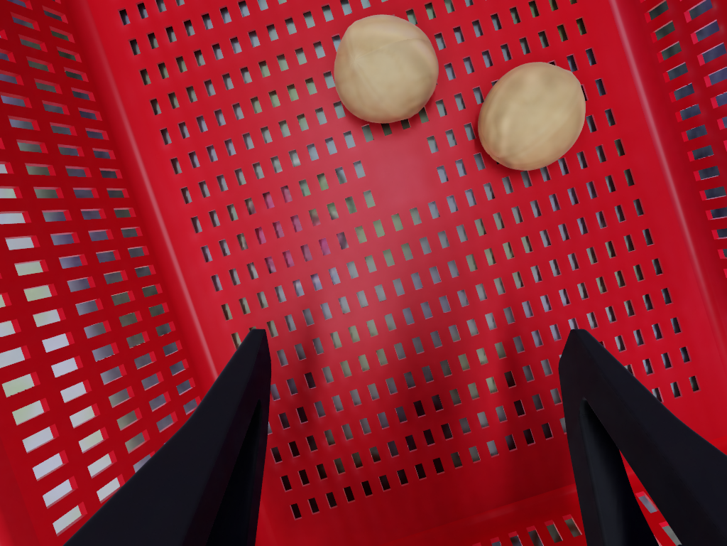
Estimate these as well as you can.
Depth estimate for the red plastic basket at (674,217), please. 0.232 m
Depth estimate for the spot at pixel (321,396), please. 0.239 m
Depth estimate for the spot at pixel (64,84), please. 0.214 m
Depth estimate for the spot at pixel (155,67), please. 0.234 m
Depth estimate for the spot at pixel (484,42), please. 0.231 m
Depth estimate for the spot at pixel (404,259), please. 0.236 m
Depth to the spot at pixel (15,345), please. 0.161 m
